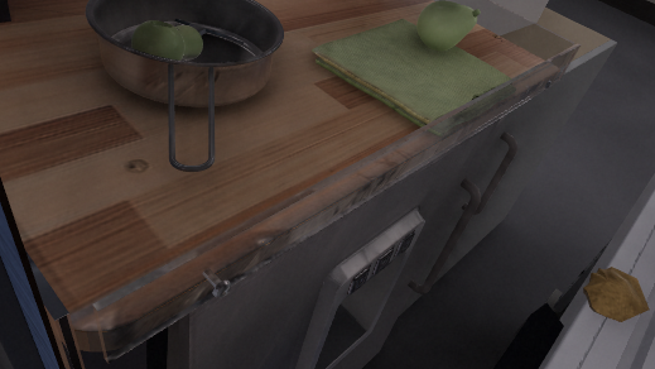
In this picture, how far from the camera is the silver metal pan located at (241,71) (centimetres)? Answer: 23.9
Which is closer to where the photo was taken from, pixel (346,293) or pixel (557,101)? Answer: pixel (346,293)
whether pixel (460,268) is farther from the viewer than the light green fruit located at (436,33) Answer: yes
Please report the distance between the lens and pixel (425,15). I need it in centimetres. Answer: 33.0
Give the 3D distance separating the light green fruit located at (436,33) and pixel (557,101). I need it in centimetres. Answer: 42.9
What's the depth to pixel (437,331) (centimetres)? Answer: 80.6
